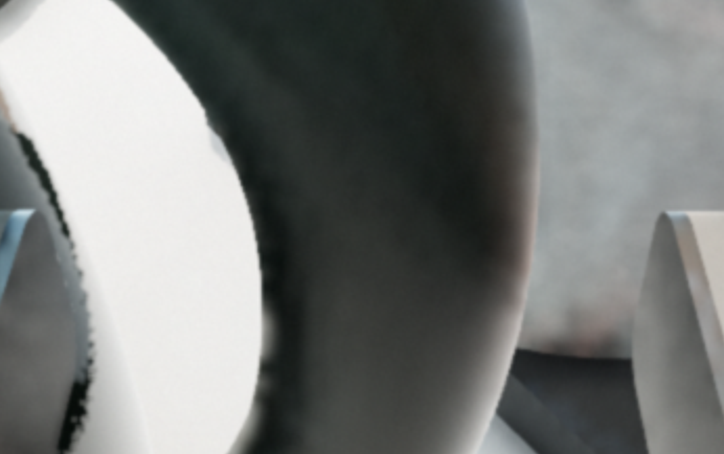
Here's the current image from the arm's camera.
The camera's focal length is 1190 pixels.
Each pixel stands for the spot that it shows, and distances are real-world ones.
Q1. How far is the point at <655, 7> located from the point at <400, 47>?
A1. 0.146 m.

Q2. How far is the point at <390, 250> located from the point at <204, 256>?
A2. 0.224 m.

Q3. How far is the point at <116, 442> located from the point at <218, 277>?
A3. 0.130 m.

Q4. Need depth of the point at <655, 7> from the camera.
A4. 0.216 m.

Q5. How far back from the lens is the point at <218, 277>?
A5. 0.306 m.

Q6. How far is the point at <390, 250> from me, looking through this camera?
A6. 0.092 m.

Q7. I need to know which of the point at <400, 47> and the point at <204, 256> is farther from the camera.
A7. The point at <204, 256>.

